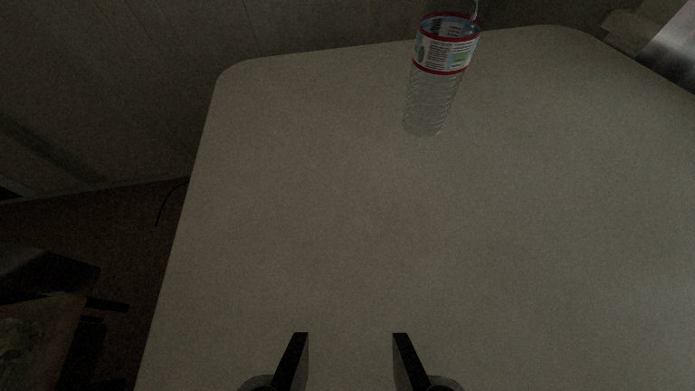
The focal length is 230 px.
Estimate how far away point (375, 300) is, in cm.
22.2
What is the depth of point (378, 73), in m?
0.44
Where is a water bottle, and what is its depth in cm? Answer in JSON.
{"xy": [455, 33], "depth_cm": 22.2}
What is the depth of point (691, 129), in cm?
33.4
